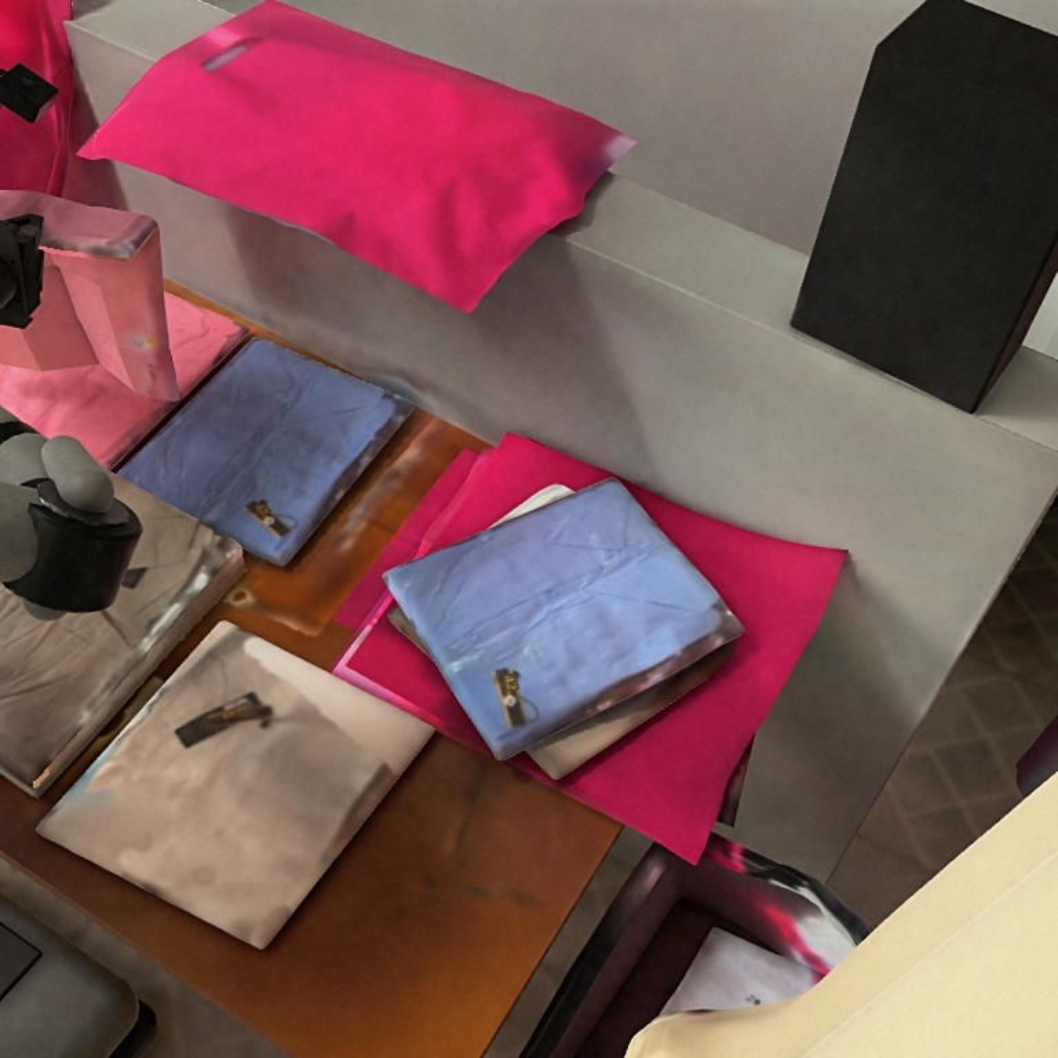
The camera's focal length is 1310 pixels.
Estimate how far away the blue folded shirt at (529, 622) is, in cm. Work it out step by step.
Physical size ~ 28.7 cm
Endpoints: (439, 668), (677, 549)
Apparent size = sqrt((677 - 439)**2 + (668 - 549)**2) = 266 px
Distance from the camera = focal length * physical size / apparent size = 1310 * 28.7 / 266 = 141.3 cm
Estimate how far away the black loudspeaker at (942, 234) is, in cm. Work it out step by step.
Physical size ~ 31.3 cm
Endpoints: (898, 378), (1010, 18)
Apparent size = sqrt((1010 - 898)**2 + (378 - 18)**2) = 377 px
Distance from the camera = focal length * physical size / apparent size = 1310 * 31.3 / 377 = 108.8 cm
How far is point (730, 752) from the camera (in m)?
1.297
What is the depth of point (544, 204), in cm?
130.8
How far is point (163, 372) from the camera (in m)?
1.410
